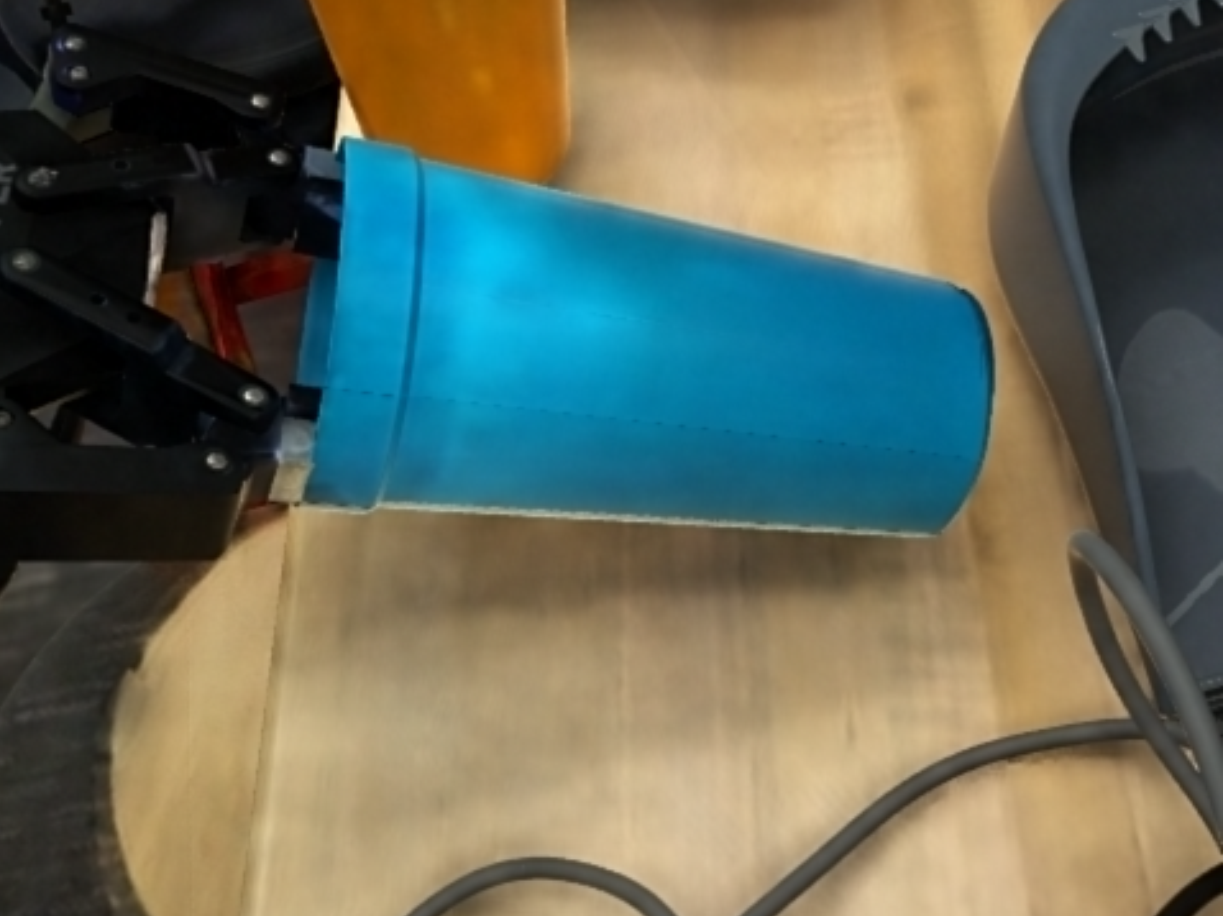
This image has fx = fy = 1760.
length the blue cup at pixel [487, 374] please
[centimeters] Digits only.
16.8
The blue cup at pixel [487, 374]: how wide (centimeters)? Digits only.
7.1
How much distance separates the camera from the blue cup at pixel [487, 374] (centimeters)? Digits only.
37.3
